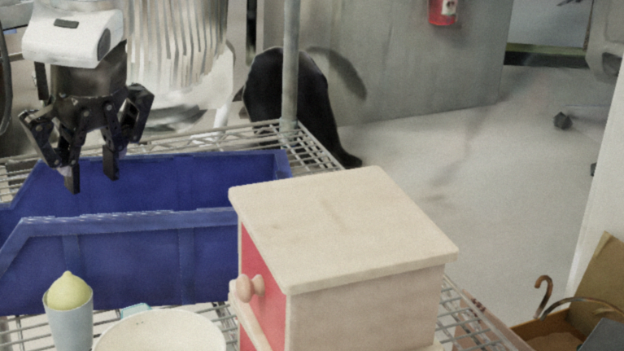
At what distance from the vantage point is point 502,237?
7.744ft

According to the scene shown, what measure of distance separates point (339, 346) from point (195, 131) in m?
0.71

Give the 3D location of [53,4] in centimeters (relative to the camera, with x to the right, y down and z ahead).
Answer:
(-23.0, -15.2, 69.1)

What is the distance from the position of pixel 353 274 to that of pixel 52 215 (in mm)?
480

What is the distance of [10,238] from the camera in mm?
788

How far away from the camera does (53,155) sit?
77.8 centimetres

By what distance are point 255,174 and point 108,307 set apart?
0.23 metres

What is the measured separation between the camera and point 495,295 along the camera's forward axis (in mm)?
2107

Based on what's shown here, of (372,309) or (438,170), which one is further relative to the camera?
(438,170)

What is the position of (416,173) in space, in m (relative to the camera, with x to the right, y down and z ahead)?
(0.360, -0.006, 2.690)

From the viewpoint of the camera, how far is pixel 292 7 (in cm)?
121.0

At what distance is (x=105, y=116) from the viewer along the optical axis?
0.80 m

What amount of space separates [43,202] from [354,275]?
0.48 m

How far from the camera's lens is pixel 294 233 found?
0.63m

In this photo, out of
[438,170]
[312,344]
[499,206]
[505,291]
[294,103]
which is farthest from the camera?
[438,170]

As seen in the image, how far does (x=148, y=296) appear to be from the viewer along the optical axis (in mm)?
871

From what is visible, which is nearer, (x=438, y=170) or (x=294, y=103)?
(x=294, y=103)
